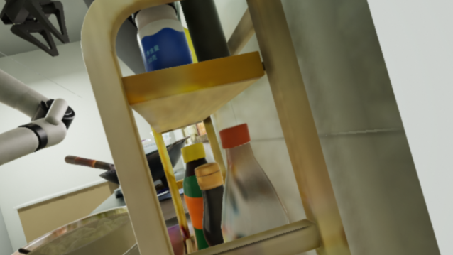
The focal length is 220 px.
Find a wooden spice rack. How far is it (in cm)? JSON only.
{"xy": [184, 99], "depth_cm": 20.6}
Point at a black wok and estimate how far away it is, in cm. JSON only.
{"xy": [104, 165], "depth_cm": 93.8}
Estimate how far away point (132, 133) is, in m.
0.156
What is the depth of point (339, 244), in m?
0.172
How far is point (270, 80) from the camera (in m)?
0.182
